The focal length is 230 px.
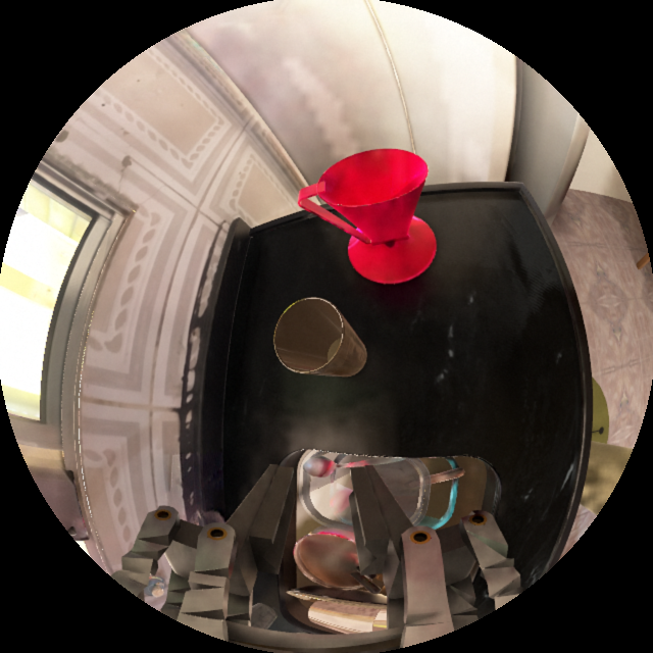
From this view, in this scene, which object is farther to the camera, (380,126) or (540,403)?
(380,126)

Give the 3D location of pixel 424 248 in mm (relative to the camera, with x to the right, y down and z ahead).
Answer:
(132, -105, 274)

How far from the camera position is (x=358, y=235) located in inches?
11.21

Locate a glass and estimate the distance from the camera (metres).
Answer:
(321, 331), 0.254 metres

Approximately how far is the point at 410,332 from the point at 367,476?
200 mm

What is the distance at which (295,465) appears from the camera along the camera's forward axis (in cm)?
31.7

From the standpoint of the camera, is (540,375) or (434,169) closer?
(540,375)

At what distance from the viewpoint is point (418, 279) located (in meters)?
0.27

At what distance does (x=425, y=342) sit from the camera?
250mm

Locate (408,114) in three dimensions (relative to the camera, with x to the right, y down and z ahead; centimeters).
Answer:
(22.1, -57.1, 39.6)

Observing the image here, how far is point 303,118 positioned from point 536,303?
66.0cm

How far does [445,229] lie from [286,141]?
53.4 centimetres

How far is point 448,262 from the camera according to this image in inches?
10.38

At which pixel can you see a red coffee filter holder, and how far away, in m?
[384,180], 0.229 m

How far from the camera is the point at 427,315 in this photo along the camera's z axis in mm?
258

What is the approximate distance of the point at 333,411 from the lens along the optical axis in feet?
0.88

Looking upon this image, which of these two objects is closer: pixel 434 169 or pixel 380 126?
pixel 380 126

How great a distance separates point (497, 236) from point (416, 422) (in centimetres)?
27.7

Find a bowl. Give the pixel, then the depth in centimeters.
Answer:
[330,547], 22.9 centimeters

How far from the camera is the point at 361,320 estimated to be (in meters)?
0.29
